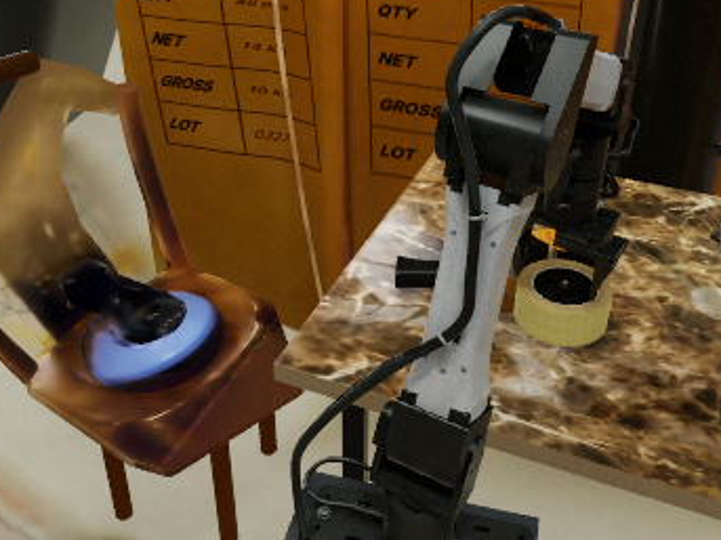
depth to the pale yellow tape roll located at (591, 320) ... 1.0 m
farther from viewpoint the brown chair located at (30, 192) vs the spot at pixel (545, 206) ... the brown chair located at (30, 192)
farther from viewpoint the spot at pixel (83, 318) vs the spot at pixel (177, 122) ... the spot at pixel (177, 122)
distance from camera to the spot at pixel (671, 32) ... 2.0 m
